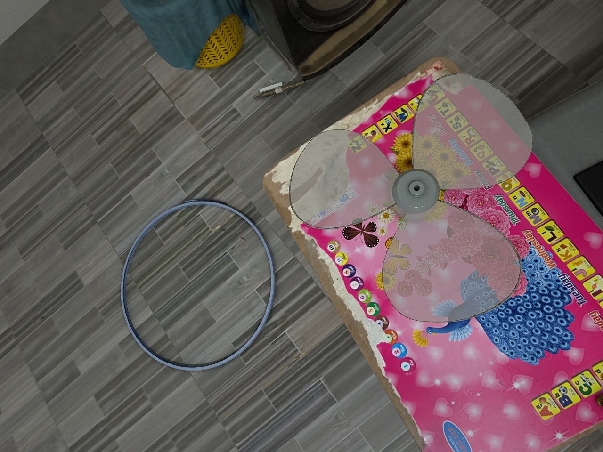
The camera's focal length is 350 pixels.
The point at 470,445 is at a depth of 51 cm.
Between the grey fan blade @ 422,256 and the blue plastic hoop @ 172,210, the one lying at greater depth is the blue plastic hoop.
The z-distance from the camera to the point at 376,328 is 56 cm.
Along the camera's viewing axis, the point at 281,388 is 86 cm out.
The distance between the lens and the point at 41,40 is 117 cm.
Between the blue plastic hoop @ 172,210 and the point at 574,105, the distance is 95 cm.
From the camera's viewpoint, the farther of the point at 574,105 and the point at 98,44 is the point at 98,44.
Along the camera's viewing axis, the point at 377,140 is 62 cm out.
